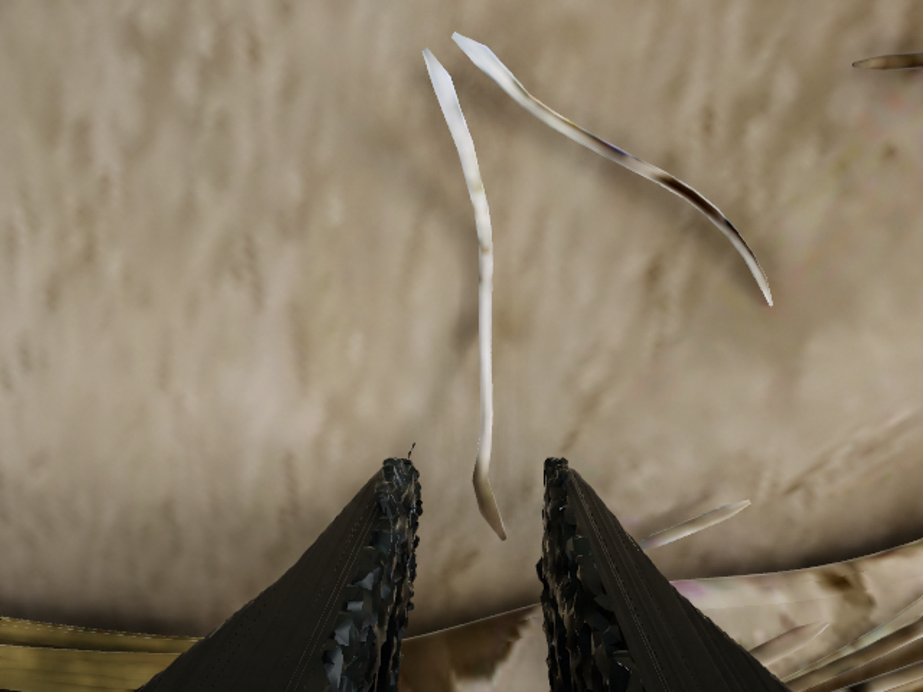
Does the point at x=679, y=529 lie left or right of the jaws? Right.
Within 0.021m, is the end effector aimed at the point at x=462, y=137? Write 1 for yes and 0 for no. 0
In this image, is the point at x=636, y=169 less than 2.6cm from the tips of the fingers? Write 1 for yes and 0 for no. 0
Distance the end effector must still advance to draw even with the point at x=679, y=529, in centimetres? About 1.0cm.
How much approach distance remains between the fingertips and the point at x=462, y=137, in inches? About 1.1in.
